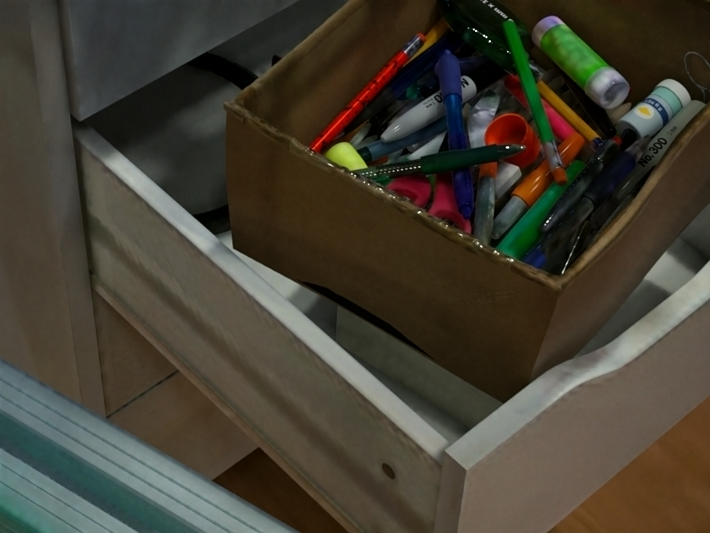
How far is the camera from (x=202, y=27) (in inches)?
37.09

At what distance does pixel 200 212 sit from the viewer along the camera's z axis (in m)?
1.055

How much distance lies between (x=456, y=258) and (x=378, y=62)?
0.192 meters

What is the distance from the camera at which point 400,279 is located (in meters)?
0.826

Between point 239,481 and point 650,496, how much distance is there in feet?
1.114

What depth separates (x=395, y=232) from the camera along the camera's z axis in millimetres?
803

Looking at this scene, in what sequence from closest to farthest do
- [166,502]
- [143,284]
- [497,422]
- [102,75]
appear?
[166,502] → [497,422] → [102,75] → [143,284]

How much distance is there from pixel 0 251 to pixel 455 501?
41.1 cm

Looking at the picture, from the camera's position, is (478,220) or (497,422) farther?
(478,220)

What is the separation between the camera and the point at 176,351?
0.983 m

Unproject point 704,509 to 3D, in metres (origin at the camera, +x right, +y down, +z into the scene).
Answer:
(0.288, 0.199, 1.334)

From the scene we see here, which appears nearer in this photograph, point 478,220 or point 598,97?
point 478,220

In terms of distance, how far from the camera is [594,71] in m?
0.918

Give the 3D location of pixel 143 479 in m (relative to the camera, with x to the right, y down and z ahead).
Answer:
(-0.054, 0.055, 0.417)

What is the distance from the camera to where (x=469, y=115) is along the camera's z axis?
0.927 metres

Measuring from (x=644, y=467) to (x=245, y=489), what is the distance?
1.097ft

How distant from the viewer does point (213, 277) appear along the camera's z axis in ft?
2.914

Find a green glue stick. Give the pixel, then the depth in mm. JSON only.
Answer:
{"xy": [580, 68], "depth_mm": 924}
